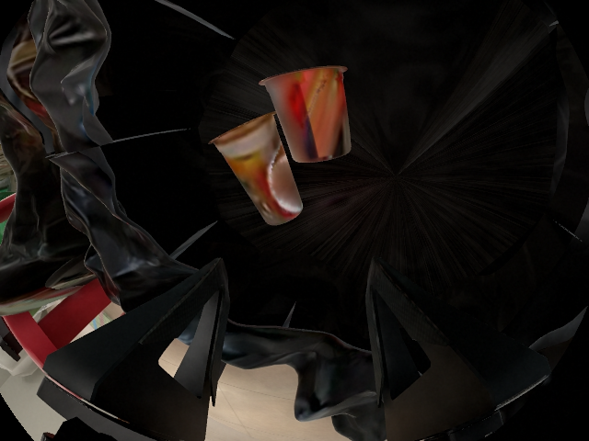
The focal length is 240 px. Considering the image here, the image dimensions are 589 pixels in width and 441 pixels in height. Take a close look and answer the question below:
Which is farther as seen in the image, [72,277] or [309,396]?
[72,277]

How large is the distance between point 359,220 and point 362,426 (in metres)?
0.185

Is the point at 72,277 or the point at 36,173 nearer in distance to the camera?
the point at 36,173

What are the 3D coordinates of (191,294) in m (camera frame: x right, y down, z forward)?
(-0.032, 0.023, 0.067)

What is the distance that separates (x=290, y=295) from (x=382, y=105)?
0.637 ft

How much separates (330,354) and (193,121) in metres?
0.233

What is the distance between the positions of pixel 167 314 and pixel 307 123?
4.98 inches

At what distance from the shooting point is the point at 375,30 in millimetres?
139

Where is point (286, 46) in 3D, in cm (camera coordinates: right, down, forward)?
(-0.7, -14.5, 15.9)

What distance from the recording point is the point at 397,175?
0.185 m

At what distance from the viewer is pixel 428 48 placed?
13.4 cm

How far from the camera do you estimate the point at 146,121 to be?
171 millimetres

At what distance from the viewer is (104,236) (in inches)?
5.48

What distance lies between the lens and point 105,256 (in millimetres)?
142

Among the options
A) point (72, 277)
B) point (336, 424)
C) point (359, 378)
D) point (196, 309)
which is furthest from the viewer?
point (72, 277)

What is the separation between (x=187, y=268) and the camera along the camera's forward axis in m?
0.151

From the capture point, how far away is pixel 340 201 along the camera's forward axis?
20.5 centimetres

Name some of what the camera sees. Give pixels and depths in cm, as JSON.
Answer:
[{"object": "orange cup", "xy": [299, 112], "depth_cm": 13.4}]
